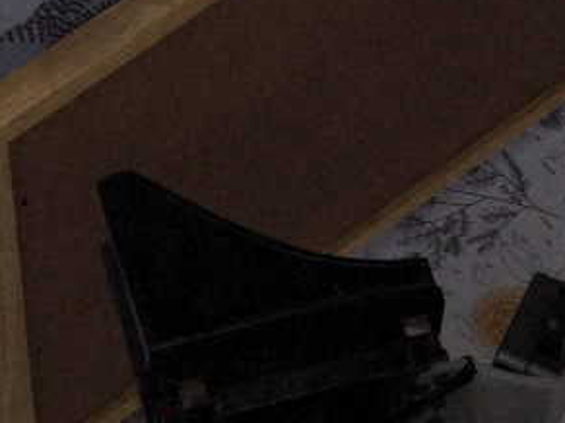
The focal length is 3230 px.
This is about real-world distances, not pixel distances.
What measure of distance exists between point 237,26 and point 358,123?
176 millimetres

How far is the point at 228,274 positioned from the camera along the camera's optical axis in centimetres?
110.9

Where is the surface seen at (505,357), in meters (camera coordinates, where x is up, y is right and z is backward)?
(-0.051, 0.078, -1.120)

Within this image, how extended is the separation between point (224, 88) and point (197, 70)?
33 mm

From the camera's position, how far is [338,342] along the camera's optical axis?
43.36 inches

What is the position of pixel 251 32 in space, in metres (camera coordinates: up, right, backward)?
(0.070, -0.012, -1.257)

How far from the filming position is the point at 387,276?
109.8 centimetres

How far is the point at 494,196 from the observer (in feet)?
5.239

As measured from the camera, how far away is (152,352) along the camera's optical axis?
1.076m

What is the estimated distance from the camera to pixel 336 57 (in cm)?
133.5

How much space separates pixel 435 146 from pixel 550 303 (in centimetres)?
37.6

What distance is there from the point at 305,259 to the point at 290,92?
0.788 feet

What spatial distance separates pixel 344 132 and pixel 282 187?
36 mm

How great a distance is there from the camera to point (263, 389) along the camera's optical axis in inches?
42.66

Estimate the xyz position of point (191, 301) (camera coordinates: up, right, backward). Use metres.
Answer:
(-0.031, -0.031, -1.104)

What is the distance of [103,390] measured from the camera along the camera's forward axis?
4.746 feet

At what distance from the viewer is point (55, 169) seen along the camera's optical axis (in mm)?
1230
